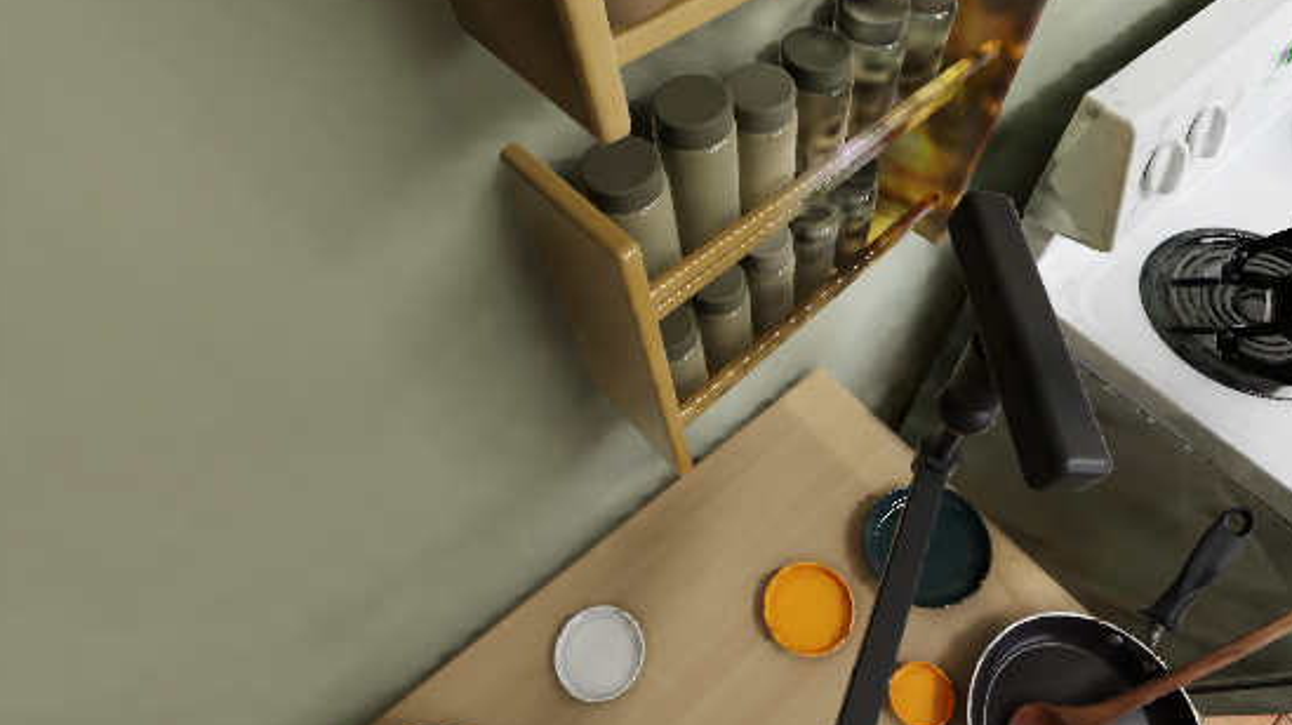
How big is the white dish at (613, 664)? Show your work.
Actual size ≈ 8.6 cm
Edges: (555, 653), (644, 653)
Apparent size = 644 − 555 = 89 px
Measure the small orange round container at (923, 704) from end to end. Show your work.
Actual size ≈ 5.9 cm
Edges: (899, 718), (943, 674)
Apparent size = √((943 − 899)² + (718 − 674)²) = 62 px
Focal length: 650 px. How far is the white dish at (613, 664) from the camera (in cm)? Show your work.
Depth = focal length × actual size ÷ apparent size = 650 × 8.6 ÷ 89 = 62.8 cm
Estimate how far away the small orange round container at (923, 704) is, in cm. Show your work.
Depth = focal length × actual size ÷ apparent size = 650 × 5.9 ÷ 62 = 61.9 cm
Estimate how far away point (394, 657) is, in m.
0.58
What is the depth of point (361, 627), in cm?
50.4
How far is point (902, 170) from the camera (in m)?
0.54
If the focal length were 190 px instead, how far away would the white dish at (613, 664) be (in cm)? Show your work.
Depth = focal length × actual size ÷ apparent size = 190 × 8.6 ÷ 89 = 18.4 cm
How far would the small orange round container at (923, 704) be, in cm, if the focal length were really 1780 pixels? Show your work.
Depth = focal length × actual size ÷ apparent size = 1780 × 5.9 ÷ 62 = 169.4 cm
